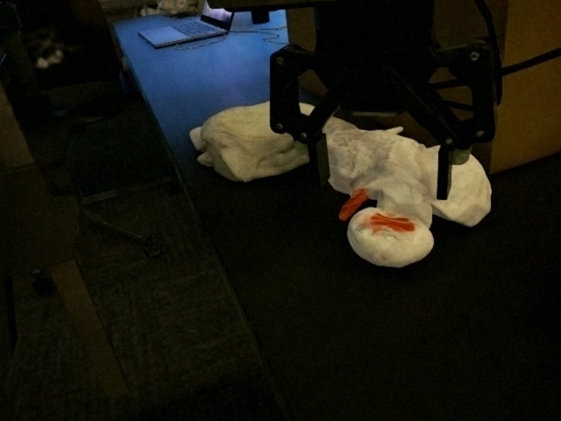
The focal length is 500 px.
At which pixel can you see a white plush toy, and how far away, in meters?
(395,235), 0.348 meters

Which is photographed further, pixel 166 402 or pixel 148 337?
pixel 148 337

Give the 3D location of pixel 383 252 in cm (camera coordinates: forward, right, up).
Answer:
(34.4, 7.1, -2.9)

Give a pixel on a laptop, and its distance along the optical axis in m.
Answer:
(169, 35), 1.466 m

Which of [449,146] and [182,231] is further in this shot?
[182,231]

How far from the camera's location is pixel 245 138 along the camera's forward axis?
58.5 centimetres

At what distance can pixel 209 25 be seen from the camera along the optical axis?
5.041 ft

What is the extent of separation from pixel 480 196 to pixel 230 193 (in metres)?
0.246

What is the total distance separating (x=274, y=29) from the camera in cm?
138.2

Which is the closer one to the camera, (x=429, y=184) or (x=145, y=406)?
(x=429, y=184)

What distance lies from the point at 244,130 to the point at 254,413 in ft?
2.632

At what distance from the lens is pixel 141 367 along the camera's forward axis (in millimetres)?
1338

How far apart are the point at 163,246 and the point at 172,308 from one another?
1.246 ft

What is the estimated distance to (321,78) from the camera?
337 mm

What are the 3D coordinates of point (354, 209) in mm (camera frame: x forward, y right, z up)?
(397, 59, 1)

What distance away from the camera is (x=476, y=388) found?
0.904ft

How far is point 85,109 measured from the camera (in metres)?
1.807

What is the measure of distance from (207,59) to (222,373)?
776 millimetres

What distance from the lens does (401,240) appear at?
34.7cm
